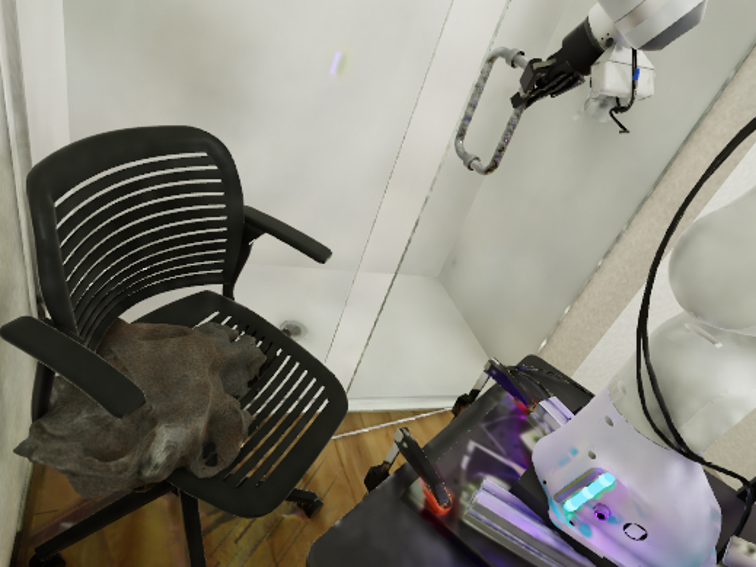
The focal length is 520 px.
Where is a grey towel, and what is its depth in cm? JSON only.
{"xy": [102, 449], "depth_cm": 84.5}
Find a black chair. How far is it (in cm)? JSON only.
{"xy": [70, 328], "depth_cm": 78.7}
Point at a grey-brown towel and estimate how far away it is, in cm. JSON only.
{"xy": [191, 373], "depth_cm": 91.9}
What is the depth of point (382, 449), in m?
1.641
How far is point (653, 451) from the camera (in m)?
0.528
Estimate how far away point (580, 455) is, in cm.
58.1
